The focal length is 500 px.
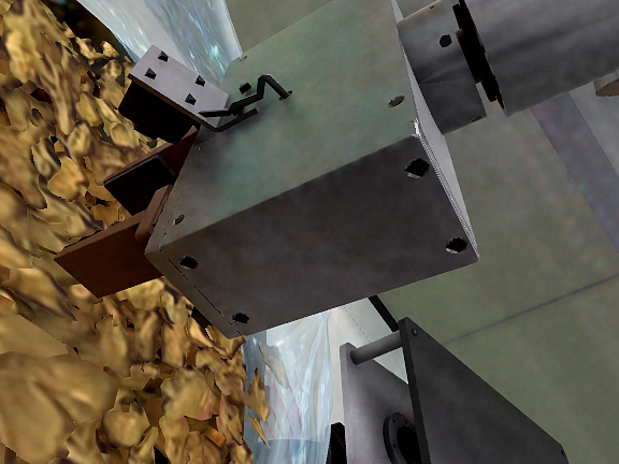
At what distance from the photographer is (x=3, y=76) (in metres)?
0.272

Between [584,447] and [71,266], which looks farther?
[584,447]

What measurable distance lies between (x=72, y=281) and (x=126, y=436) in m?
0.097

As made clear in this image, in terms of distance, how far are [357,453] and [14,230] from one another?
45.2 centimetres

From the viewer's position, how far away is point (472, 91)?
0.521 feet

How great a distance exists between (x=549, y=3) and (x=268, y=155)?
3.46 inches

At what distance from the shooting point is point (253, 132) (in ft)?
0.538

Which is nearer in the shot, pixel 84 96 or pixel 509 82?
pixel 509 82

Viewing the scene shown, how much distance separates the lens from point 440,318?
144.0cm

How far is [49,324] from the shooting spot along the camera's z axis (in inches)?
11.17

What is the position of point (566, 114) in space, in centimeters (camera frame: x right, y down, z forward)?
(57.1, -26.2, 115.2)

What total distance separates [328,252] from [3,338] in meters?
0.154

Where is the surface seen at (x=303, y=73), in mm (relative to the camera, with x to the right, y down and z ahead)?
(-2, -56, 179)

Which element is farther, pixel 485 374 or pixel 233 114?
pixel 485 374

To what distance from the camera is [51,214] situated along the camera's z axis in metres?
0.289

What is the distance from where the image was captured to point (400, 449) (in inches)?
24.76

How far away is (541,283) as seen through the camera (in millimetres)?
1323
